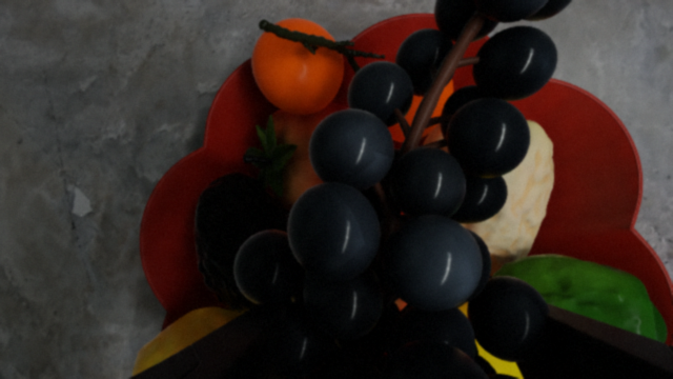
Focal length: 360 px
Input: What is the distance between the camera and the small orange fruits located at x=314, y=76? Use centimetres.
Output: Close to 15.3 centimetres.
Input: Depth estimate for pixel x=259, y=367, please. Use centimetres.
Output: 6.4 centimetres from the camera.
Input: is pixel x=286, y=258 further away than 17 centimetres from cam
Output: no
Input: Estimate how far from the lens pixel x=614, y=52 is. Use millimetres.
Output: Roughly 215 millimetres from the viewpoint.
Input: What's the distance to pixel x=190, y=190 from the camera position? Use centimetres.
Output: Around 19.6 centimetres.
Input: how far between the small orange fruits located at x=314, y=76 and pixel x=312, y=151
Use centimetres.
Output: ~9.1 centimetres
